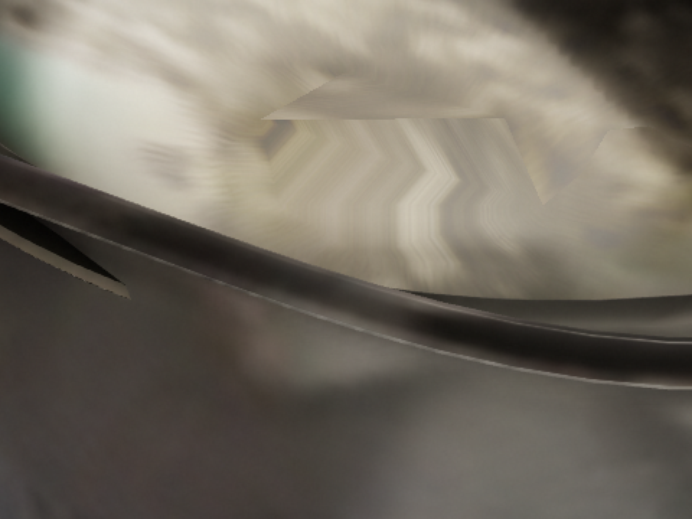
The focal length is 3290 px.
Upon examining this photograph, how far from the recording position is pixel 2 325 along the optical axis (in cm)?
41.4

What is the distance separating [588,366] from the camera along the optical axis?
371 mm

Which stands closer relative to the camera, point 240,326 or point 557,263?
point 240,326

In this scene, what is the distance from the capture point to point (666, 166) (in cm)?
53.3

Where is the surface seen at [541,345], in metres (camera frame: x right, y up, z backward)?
(0.022, -0.010, -0.372)

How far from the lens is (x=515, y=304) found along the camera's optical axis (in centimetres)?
39.9

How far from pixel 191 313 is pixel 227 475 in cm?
2.2

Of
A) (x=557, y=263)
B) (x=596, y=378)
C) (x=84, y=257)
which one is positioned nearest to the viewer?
(x=596, y=378)

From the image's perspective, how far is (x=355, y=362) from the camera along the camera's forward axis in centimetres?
38.4

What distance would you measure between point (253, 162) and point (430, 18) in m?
0.050

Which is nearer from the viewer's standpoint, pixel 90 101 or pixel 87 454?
pixel 87 454

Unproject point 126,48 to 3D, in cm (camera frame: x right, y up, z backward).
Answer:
(-3.5, 3.4, -53.0)

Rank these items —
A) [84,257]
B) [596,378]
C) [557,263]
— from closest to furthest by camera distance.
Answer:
[596,378] < [84,257] < [557,263]

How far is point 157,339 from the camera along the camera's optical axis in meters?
0.397

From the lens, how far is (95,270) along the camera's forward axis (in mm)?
397

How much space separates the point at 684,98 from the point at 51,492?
0.544 ft

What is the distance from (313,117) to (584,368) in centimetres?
16.5

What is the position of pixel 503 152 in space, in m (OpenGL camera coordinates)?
(0.025, 0.017, -0.531)

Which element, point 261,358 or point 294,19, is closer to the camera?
point 261,358

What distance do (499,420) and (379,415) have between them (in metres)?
0.015

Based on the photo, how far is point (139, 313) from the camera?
0.397 meters

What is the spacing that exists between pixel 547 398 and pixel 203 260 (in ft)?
0.141

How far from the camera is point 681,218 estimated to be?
525mm
